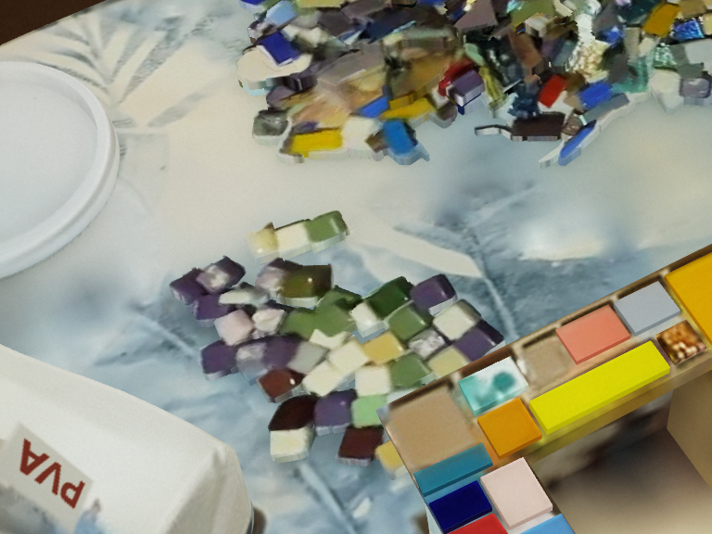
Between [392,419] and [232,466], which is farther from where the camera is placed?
[232,466]

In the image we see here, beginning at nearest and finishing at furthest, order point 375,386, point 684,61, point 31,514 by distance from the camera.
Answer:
point 31,514 → point 375,386 → point 684,61

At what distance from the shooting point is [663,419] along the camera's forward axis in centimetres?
53.1

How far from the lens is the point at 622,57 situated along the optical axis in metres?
0.652

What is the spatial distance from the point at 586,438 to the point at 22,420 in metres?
0.181

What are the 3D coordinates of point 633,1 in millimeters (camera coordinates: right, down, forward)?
(117, -112, 670)

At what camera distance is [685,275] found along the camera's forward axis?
18.52 inches

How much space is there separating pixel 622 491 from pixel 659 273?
88mm

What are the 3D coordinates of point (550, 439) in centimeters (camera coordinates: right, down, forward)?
(5.5, 4.9, 44.7)

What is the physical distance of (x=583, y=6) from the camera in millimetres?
663

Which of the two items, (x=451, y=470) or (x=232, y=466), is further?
(x=232, y=466)

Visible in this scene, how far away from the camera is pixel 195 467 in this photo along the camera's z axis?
0.484m

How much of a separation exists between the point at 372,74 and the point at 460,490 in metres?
0.264

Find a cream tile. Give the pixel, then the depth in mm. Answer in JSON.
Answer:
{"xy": [261, 251], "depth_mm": 612}

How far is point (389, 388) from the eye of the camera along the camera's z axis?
1.856ft

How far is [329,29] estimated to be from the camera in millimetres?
674

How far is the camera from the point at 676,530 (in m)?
0.514

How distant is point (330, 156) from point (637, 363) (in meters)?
0.220
